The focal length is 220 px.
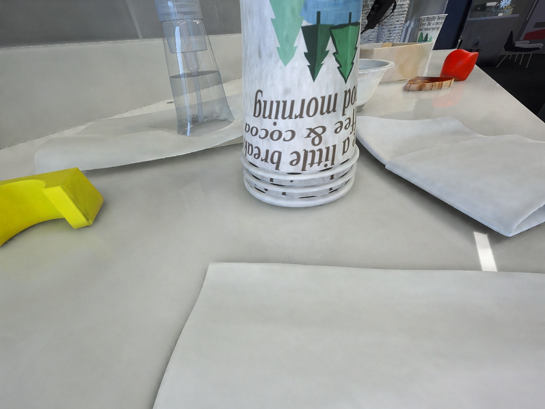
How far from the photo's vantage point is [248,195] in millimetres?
166

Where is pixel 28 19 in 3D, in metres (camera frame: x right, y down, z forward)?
(-0.325, -0.246, 0.292)

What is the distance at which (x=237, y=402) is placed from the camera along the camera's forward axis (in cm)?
6.7

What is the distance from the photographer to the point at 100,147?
8.40 inches

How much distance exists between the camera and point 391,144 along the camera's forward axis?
20.2 centimetres

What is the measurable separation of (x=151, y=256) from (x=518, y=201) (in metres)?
0.195

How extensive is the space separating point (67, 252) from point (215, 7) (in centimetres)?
65.9

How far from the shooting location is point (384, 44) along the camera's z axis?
53.0 centimetres

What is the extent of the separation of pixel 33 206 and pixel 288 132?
17.8 centimetres

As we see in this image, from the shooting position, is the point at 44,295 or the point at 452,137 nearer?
the point at 44,295

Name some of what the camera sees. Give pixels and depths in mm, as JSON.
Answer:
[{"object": "clear soap pump bottle", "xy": [189, 48], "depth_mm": 222}, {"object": "tissue", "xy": [505, 170], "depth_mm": 128}, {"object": "yellow arch block", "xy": [39, 190], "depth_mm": 143}, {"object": "paper cup", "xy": [426, 27], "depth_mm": 849}, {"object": "brown toy steak", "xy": [413, 83], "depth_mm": 385}]

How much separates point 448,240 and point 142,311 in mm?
159

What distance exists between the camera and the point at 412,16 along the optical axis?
928mm

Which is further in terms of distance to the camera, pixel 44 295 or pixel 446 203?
pixel 446 203

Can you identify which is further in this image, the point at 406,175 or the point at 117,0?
the point at 117,0

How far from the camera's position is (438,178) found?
14.0 cm

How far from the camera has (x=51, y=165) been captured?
198mm

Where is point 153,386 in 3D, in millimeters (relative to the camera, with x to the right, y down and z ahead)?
(-42, 64, 77)
